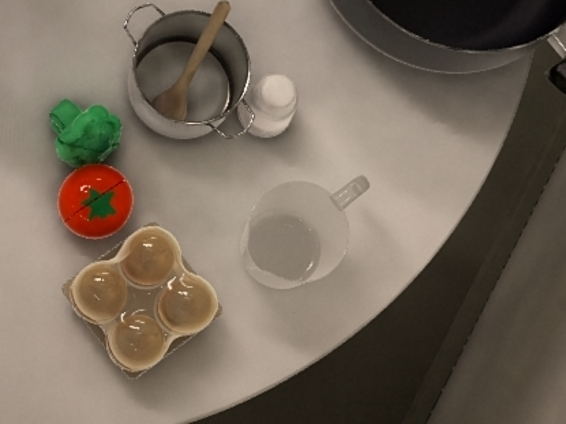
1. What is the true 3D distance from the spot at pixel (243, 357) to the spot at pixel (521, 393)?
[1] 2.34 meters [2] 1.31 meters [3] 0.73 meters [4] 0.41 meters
4
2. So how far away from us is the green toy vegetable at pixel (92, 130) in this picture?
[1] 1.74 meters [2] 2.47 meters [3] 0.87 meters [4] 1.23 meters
1
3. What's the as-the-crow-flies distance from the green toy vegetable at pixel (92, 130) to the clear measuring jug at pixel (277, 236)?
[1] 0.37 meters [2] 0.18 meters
2
